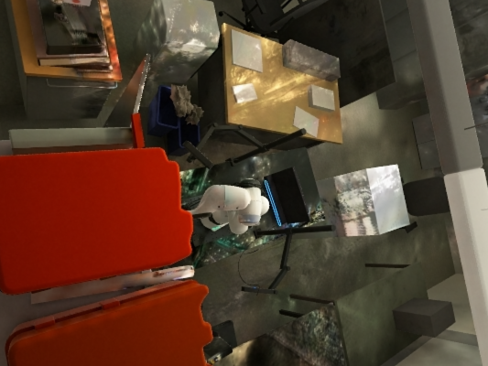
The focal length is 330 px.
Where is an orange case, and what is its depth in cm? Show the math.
Location: (70, 212)
Opposite edges: (72, 152), (100, 280)
Apparent size = √((100 - 72)² + (280 - 152)²) = 131 px
Physical size ≈ 33.8 cm
Depth = focal length × physical size / apparent size = 330 × 33.8 / 131 = 85.1 cm
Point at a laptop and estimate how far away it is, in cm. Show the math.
Location: (286, 203)
Opposite edges: (278, 172), (295, 223)
Apparent size = √((295 - 278)² + (223 - 172)²) = 54 px
Physical size ≈ 37.6 cm
Depth = focal length × physical size / apparent size = 330 × 37.6 / 54 = 229.8 cm
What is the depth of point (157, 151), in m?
0.96
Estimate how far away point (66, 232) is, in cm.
81.3
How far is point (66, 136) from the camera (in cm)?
94.3
